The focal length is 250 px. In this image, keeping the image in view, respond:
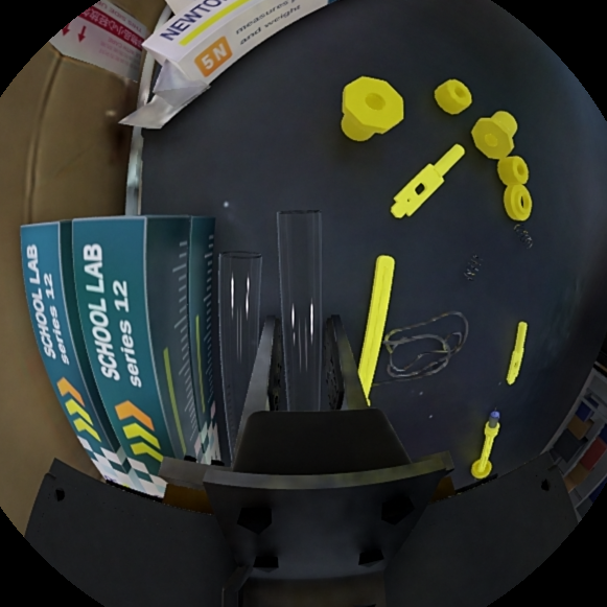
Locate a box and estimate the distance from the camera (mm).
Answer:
(139, 293), 58 mm

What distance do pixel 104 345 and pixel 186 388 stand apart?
1.63 inches

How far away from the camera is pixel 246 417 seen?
0.232 ft

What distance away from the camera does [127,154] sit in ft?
0.353

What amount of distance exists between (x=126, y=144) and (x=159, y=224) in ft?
0.368

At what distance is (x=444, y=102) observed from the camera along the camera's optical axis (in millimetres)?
84

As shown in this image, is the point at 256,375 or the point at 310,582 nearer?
the point at 310,582

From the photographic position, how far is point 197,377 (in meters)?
0.107

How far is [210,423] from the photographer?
0.431 feet

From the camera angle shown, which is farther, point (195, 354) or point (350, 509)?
point (195, 354)

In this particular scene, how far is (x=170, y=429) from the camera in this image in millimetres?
76

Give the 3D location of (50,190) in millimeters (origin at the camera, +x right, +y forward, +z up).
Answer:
(-110, 59, 50)

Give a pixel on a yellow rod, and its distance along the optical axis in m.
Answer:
(376,318), 0.120 m

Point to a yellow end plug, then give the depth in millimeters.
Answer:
[359,120], 71 millimeters

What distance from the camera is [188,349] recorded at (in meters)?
0.095

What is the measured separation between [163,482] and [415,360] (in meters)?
0.155

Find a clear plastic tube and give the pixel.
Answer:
(305,298)

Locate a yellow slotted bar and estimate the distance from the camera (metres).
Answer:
[516,354], 0.137 metres

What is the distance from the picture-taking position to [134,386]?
0.068 m

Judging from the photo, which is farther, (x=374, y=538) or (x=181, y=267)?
(x=181, y=267)

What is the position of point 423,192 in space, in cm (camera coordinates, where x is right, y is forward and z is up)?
(5.9, 10.3, 5.4)

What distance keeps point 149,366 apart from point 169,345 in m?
0.012
